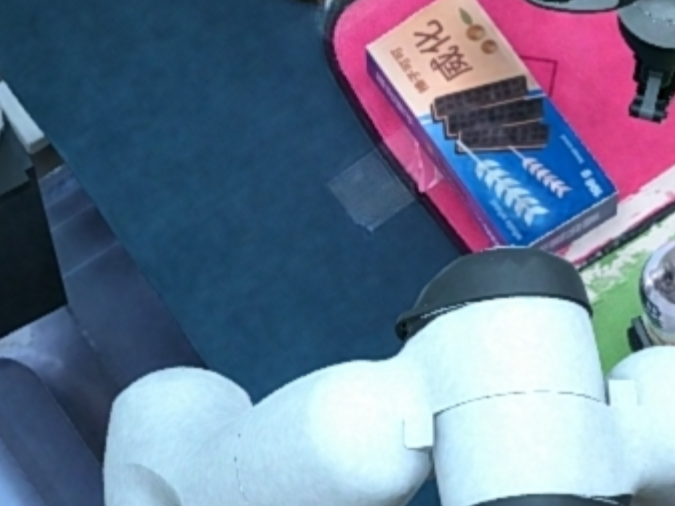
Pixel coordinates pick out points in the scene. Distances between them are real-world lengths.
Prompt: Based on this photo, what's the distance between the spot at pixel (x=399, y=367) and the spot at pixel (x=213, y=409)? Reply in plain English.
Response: The 3D distance between the spot at pixel (x=399, y=367) and the spot at pixel (x=213, y=409) comes to 23 cm.

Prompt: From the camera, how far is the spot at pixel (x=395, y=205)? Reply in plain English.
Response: The camera is separated from the spot at pixel (x=395, y=205) by 352 cm.

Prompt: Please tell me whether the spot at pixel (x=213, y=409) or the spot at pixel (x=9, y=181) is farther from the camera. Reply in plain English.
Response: Measured from the camera, the farther of the spot at pixel (x=213, y=409) and the spot at pixel (x=9, y=181) is the spot at pixel (x=9, y=181).

